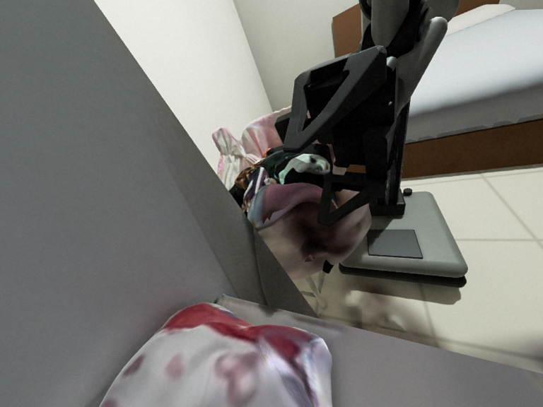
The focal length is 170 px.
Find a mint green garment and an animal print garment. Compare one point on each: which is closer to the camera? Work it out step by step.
Mint green garment: at (297, 162), depth ~ 54.2 cm
Animal print garment: at (239, 180), depth ~ 68.9 cm
Depths: 54.2 < 68.9
Answer: mint green garment
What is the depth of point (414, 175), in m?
1.228
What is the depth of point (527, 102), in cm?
82.4
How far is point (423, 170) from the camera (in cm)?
118.5
